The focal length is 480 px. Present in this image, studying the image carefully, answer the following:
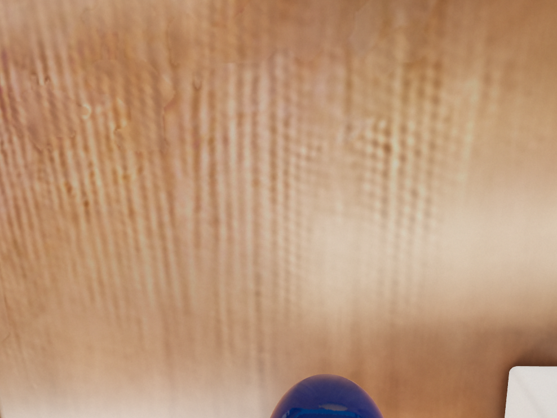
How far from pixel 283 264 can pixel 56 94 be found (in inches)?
3.80

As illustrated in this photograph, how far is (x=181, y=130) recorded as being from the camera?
161 mm

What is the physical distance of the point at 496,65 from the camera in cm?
14.7

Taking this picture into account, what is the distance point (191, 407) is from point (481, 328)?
115 millimetres

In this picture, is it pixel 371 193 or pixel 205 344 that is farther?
pixel 205 344

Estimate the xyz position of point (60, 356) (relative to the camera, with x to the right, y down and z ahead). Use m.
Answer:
(-0.086, 0.058, 0.190)

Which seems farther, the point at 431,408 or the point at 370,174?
the point at 431,408

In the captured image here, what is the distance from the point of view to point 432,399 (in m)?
0.182

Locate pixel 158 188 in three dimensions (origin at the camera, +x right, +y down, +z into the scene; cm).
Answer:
(-4.2, -0.7, 16.7)

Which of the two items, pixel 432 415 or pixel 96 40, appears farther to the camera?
pixel 432 415

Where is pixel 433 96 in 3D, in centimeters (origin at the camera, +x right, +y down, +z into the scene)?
(4.9, -3.5, 15.1)

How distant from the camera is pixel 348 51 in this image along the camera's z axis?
0.149m

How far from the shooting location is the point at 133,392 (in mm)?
192

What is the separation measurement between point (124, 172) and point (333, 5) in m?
0.088

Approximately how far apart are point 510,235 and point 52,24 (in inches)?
6.53

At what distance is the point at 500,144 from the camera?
15.4cm

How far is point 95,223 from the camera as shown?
17.3 centimetres

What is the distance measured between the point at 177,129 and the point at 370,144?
64mm

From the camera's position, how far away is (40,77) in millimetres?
159

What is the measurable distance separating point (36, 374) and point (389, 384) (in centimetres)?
14.0

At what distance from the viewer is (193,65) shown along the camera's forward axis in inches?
6.08
